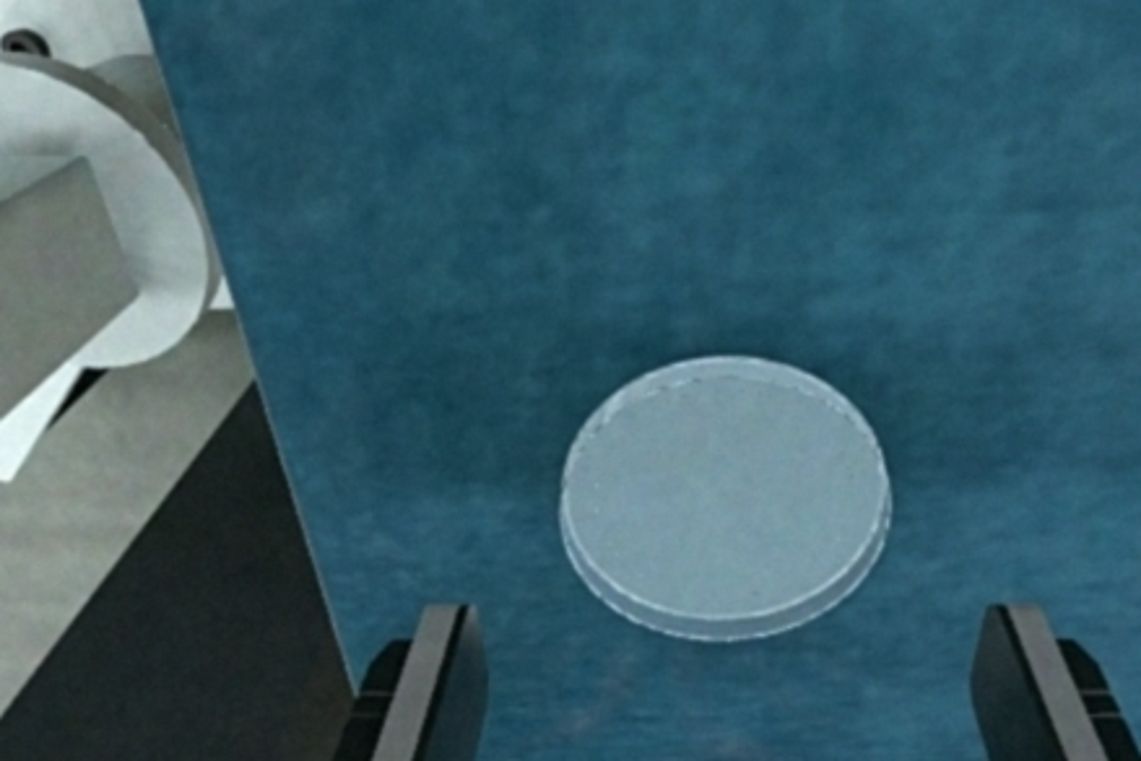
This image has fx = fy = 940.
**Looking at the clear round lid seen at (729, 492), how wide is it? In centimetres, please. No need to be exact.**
About 6 centimeters, judging by the image.

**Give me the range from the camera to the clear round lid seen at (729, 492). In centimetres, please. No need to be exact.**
The camera is 18 centimeters from the clear round lid seen at (729, 492).

